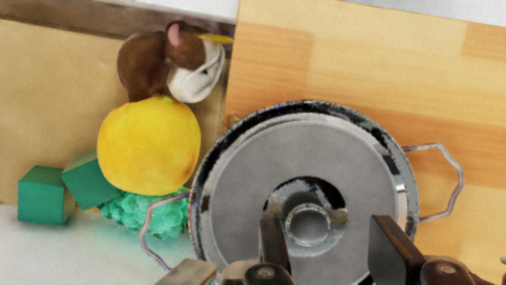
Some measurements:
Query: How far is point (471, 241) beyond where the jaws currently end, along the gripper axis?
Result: About 6.3 cm, forward only.
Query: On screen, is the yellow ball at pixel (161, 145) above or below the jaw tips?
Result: The yellow ball at pixel (161, 145) appears above the jaw tips in the frame.
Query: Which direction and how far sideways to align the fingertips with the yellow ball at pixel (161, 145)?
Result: My estimate is 7.3 cm to the left.
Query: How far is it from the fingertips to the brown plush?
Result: Roughly 14.3 cm.
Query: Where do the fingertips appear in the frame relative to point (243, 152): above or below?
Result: In the frame, the fingertips are below point (243, 152).
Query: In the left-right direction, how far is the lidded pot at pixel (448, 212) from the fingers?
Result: Roughly 6.3 cm to the right for the lidded pot at pixel (448, 212).
